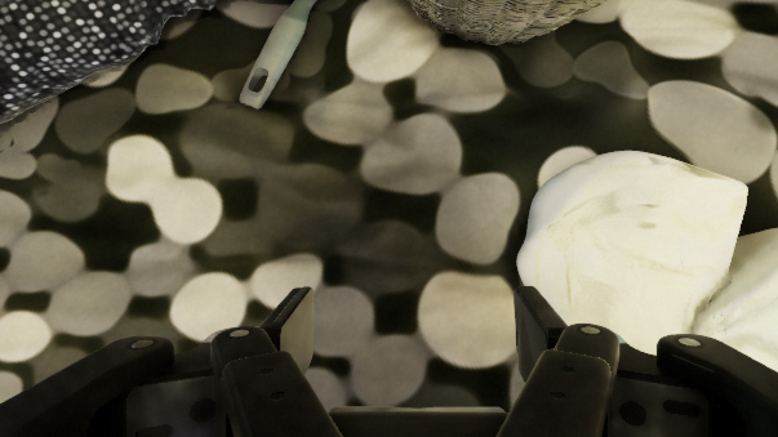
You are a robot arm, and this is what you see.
(1) Relative to the TCP, is point 323,386 off to the right?
Solution: No
(2) In the wrist camera image, does the gripper need to move up or down to point straight at point 323,386? Tell me briefly.
Solution: Looks like down.
(3) For point 29,164, what's the left/right correction for the gripper in mm? Tell me briefly.
Solution: It comes to 305 mm left.
(4) Ignoring left-right and up-down, how far ahead of the fingers along the gripper's axis is point 29,164 in mm? Tell me briefly.
Solution: 235 mm.
(5) How much more forward travel do the fingers need to be level with point 323,386 in mm? Tell me briefly.
Solution: About 199 mm along the axis.
